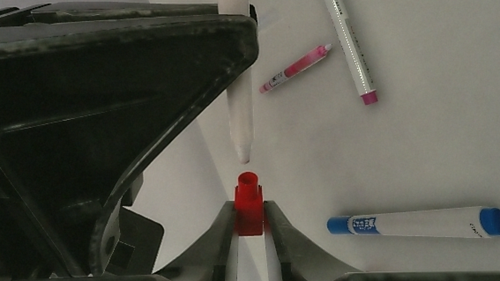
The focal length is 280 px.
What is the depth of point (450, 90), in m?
0.150
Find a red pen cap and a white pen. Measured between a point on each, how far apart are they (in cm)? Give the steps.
Red pen cap: at (243, 205), depth: about 12.8 cm
White pen: at (498, 222), depth: about 14.4 cm
Offset across the image: about 13.0 cm
Depth offset = 14.4 - 12.8 = 1.6 cm
Total distance = sqrt(offset across the image^2 + depth offset^2) = sqrt(13.0^2 + 1.6^2) = 13.1 cm
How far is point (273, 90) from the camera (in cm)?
30.7
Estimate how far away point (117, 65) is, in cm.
8.7
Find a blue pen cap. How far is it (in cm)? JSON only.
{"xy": [333, 225], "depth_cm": 25.6}
